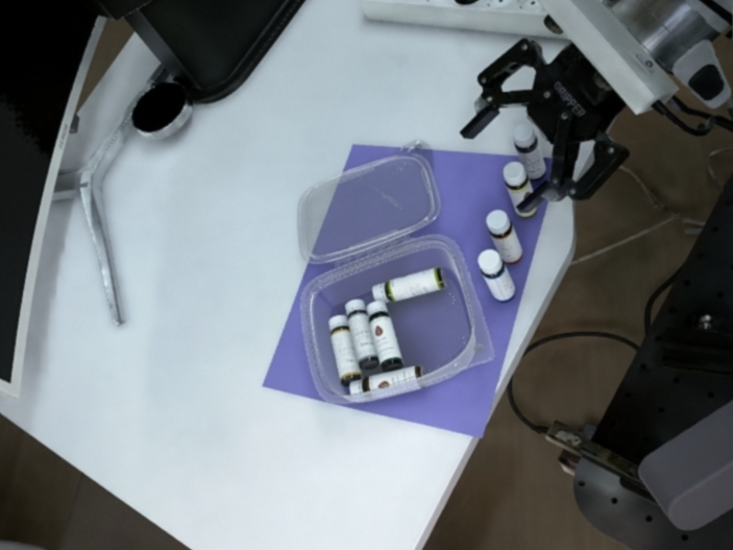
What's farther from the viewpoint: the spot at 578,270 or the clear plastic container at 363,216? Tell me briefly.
The spot at 578,270 is further.
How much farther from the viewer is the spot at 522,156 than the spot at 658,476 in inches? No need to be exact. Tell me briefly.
About 18 inches further away.
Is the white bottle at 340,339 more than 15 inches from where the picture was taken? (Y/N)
Y
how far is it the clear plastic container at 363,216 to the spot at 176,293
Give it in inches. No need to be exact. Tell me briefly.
~10 inches
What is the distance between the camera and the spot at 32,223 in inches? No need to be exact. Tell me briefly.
That's 40 inches.
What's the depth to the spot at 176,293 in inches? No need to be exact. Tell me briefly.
41 inches, roughly.
